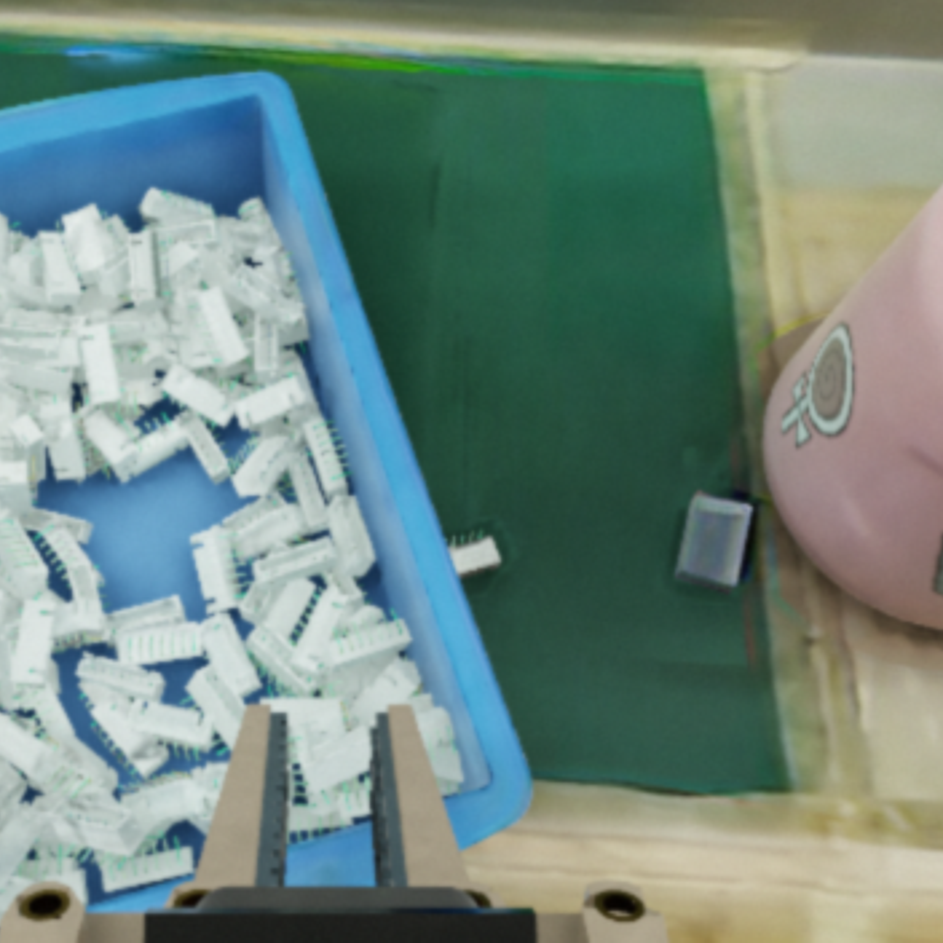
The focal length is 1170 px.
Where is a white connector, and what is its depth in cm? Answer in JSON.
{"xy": [151, 247], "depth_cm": 29.8}
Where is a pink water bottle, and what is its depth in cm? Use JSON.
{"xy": [866, 467], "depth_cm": 25.9}
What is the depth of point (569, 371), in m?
0.330
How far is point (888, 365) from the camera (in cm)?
24.2
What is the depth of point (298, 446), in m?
0.310
